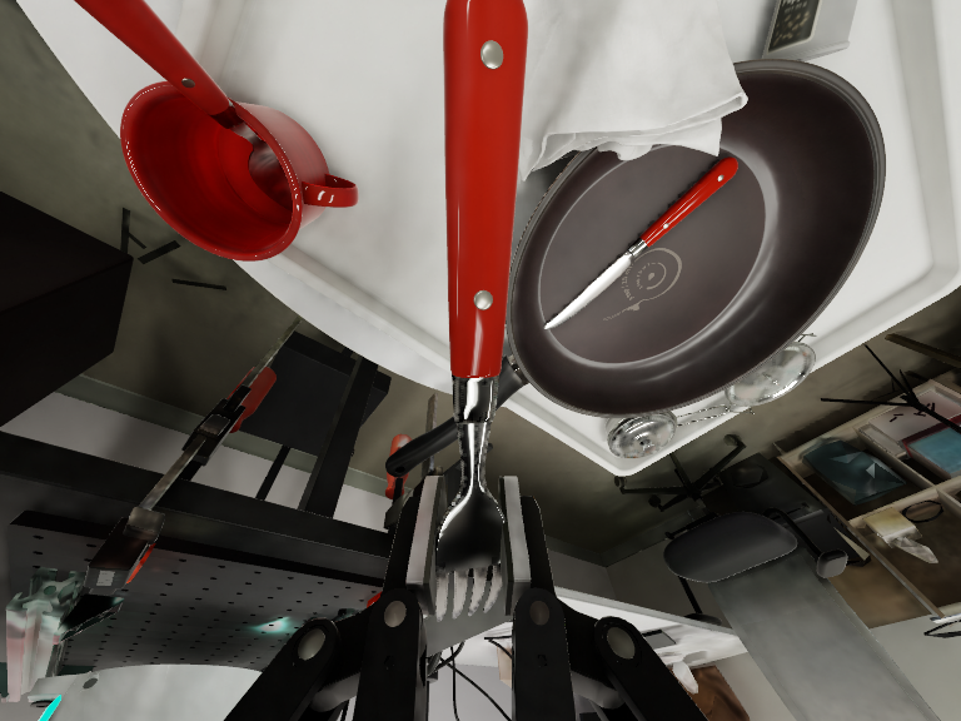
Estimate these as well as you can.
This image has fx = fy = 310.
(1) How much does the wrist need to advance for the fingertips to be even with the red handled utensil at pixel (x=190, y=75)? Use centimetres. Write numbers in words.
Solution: ten centimetres
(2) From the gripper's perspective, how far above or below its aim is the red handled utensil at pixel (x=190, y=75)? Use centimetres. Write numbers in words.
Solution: up fourteen centimetres
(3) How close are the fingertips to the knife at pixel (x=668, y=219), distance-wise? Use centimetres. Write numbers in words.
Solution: twenty-nine centimetres
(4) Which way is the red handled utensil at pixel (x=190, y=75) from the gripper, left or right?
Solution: left
